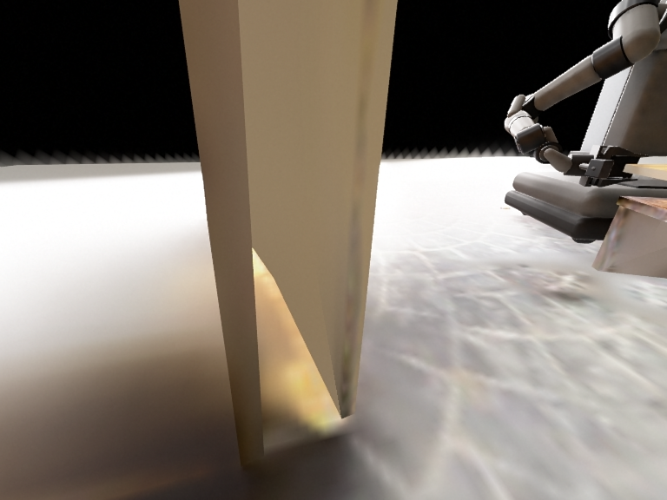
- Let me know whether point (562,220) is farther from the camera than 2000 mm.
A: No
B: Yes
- A
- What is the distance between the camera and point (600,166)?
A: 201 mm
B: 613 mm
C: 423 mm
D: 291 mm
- B
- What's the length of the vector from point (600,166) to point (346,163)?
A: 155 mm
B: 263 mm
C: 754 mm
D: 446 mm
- C
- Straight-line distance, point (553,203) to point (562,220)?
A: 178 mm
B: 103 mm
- B
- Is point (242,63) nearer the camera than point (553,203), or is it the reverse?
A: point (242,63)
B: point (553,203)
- A
